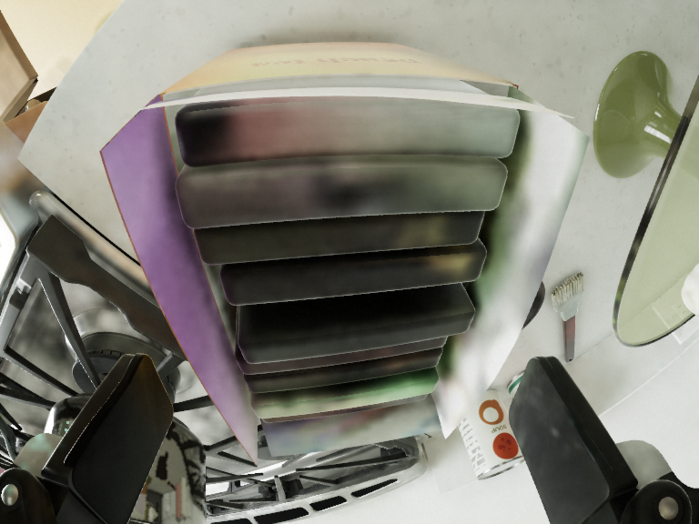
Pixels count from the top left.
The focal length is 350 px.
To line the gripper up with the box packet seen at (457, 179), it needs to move 1.0 inches right.
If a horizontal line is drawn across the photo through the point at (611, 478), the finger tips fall above it.
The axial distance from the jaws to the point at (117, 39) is 3.5 inches.
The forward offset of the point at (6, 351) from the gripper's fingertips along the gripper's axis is 2.8 inches.
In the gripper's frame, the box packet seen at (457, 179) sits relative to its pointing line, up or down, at 1.8 inches up.
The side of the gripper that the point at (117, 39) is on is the left.
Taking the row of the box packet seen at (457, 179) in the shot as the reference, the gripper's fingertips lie below it.
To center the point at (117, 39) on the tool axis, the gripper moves 4.5 inches left and 4.4 inches up.
